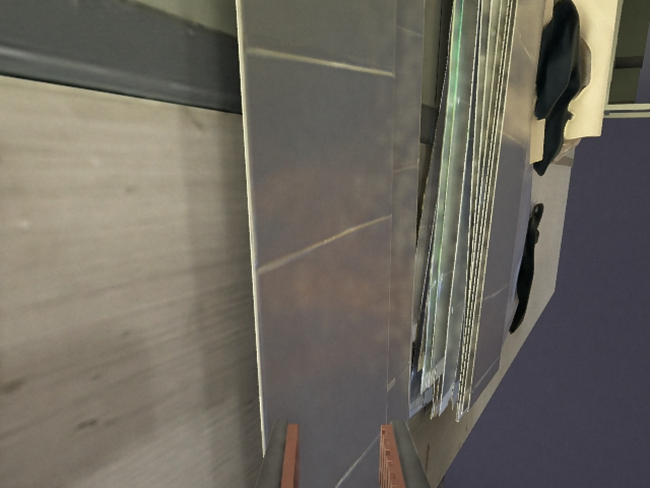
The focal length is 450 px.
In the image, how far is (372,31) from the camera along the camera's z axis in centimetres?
17.8

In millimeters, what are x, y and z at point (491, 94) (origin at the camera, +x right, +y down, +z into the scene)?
(105, -95, 288)

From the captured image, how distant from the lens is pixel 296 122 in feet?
0.476

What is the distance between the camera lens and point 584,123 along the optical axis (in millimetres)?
523

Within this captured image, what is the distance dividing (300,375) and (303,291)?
0.032m

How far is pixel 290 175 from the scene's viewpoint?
0.147m

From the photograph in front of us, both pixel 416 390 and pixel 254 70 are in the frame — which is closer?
pixel 254 70

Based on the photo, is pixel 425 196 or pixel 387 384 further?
pixel 425 196

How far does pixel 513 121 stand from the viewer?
322 mm

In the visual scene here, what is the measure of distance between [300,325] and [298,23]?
0.326 feet

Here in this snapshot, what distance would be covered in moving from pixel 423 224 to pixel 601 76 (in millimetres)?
364

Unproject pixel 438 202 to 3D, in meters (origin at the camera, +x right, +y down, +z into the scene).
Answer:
(0.071, -0.026, 0.287)

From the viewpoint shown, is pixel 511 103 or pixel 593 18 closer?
pixel 511 103

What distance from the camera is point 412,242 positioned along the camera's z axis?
249 mm

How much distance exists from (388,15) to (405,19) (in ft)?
0.074

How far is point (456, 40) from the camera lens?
10.72 inches

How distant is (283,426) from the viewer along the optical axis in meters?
0.128
